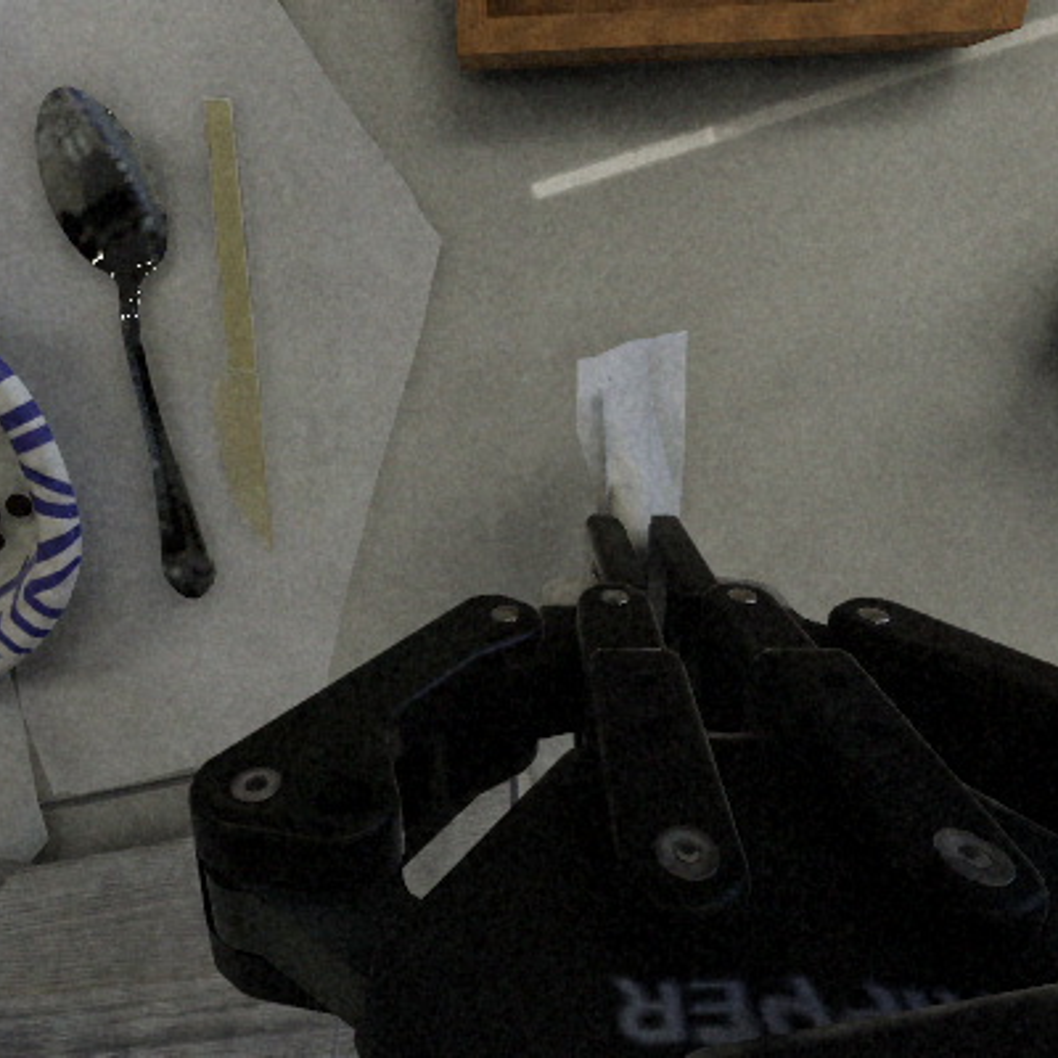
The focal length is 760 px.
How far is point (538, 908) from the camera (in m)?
0.071
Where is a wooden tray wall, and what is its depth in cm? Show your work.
Position in the image: (696, 27)
Edge pixels: (458, 42), (994, 17)
Size in pixels = √((994 − 458)² + (42 − 17)²) = 537 px
Physical size ≈ 14.2 cm
Distance = focal length × physical size / size in pixels = 760 × 14.2 / 537 = 20.1 cm
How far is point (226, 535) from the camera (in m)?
0.287
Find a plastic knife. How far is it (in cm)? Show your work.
Position in the image: (236, 302)
Edge pixels: (211, 97), (247, 526)
Size in pixels = √((247 − 211)² + (526 − 97)²) = 431 px
Physical size ≈ 13.9 cm
Distance = focal length × physical size / size in pixels = 760 × 13.9 / 431 = 24.5 cm
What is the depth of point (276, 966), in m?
0.082
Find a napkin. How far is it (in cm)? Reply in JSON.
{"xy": [638, 413], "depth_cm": 18.2}
